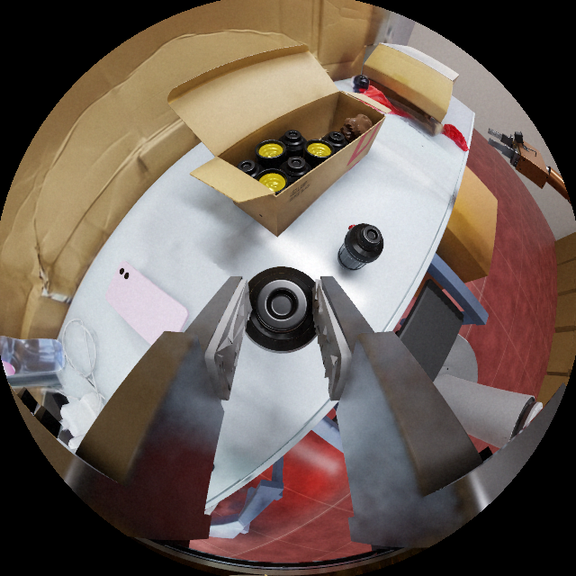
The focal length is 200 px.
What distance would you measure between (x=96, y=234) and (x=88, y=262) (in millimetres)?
51

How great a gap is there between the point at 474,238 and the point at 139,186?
3.166ft

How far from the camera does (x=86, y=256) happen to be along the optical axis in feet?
0.693

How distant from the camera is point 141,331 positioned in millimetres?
204

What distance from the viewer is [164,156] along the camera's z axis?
23.6 centimetres

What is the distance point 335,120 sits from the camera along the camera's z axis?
245 millimetres

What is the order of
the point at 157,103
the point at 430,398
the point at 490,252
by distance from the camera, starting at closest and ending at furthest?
the point at 430,398, the point at 157,103, the point at 490,252

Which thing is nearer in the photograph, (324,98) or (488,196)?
(324,98)

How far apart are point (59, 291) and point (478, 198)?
4.364ft

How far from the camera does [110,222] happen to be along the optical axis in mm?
224

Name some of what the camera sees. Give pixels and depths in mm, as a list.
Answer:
- open brown cardboard box (248, 94): 145 mm
- smartphone (141, 303): 210 mm
- small black flashlight (359, 238): 172 mm
- packed cylinder (267, 150): 195 mm

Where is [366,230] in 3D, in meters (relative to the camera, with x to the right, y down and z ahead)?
(0.070, -0.051, 0.167)

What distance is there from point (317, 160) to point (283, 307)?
7.23 inches

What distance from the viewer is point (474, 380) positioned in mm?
587

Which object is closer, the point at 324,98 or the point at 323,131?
the point at 324,98

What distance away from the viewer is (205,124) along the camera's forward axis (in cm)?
14.0

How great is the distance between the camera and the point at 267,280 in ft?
0.260

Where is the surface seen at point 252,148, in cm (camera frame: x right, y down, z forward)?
(-3.9, -15.3, 18.6)
